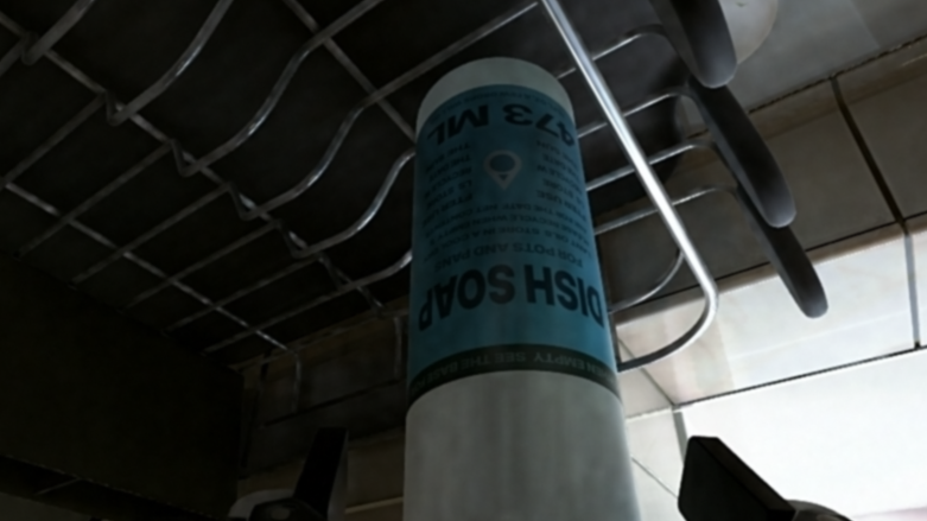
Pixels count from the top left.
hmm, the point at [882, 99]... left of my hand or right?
It's right for the point at [882, 99].
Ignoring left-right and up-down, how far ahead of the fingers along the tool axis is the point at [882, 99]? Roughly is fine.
About 15 centimetres along the axis.
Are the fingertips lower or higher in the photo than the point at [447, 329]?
In the photo, the fingertips appear lower than the point at [447, 329].
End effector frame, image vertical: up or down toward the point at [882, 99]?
In the picture, up.
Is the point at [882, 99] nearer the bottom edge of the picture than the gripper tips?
No.
